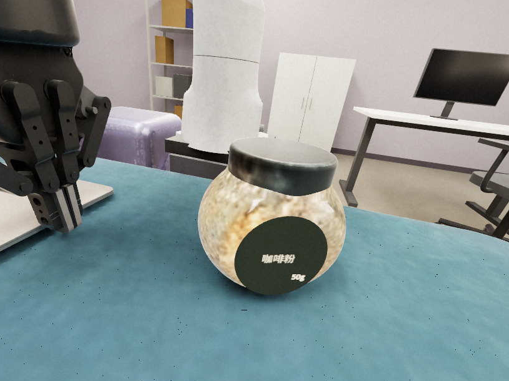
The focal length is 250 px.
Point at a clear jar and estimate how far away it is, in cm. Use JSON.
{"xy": [278, 248], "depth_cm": 14.4}
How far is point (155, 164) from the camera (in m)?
0.58
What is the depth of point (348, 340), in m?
0.15
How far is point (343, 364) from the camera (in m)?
0.13
